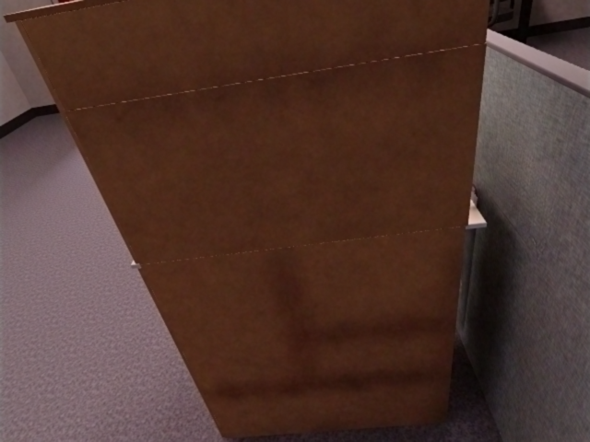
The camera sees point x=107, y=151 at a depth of 62.5 cm.
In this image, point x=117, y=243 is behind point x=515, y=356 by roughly 119.4 cm.
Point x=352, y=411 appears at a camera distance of 102.5 cm.
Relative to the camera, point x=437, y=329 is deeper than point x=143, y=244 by 11.9 cm.
